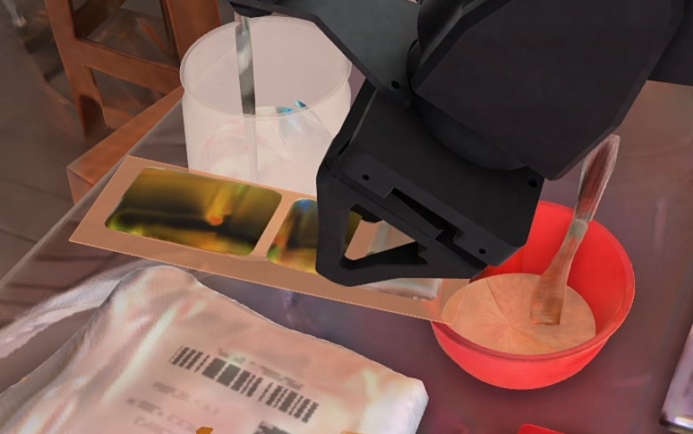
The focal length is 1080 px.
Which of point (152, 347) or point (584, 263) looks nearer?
point (152, 347)

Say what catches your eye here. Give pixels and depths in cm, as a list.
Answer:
- white parcel [54, 427]: 47.0 cm
- spoon [593, 172]: 54.1 cm
- long metal utensil [243, 42]: 58.4 cm
- flat tan packaging [242, 226]: 44.8 cm

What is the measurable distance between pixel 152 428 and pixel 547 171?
22.7cm

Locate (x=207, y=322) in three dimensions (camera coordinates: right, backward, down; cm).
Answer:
(-6.7, -51.9, 5.1)

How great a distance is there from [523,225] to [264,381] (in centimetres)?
18.4

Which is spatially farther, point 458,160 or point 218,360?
point 218,360

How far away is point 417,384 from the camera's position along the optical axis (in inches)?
19.83

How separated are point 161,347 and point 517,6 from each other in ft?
0.91

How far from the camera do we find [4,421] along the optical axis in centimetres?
48.0

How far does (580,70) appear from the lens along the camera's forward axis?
303 mm

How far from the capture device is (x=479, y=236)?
1.126 feet

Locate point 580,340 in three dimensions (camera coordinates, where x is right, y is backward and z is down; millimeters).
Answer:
(116, -534, 61)

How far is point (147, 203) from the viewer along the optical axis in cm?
46.1

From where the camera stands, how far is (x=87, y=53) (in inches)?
67.00

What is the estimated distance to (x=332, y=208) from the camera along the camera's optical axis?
38.0 cm

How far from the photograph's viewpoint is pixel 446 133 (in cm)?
34.9

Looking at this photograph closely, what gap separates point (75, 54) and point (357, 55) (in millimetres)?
1450

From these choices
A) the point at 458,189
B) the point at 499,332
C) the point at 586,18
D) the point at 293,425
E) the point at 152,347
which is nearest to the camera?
the point at 586,18
